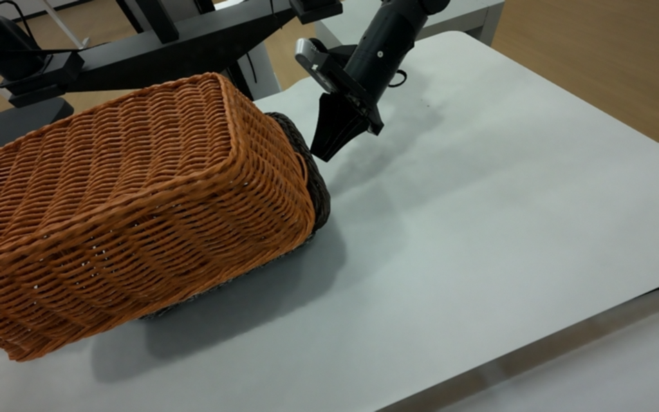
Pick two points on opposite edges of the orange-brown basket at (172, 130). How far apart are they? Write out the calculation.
Physical size ≈ 18.4 cm
Opposite edges: (93, 107), (172, 303)
Apparent size = √((172 - 93)² + (303 - 107)²) = 211 px
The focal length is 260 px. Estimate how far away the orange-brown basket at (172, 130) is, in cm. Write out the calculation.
Depth = focal length × physical size / apparent size = 260 × 18.4 / 211 = 22.7 cm
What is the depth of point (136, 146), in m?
0.206
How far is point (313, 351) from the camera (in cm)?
27.4
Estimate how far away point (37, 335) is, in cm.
21.2
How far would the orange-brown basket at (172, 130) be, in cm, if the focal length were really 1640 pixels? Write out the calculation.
Depth = focal length × physical size / apparent size = 1640 × 18.4 / 211 = 143.0 cm
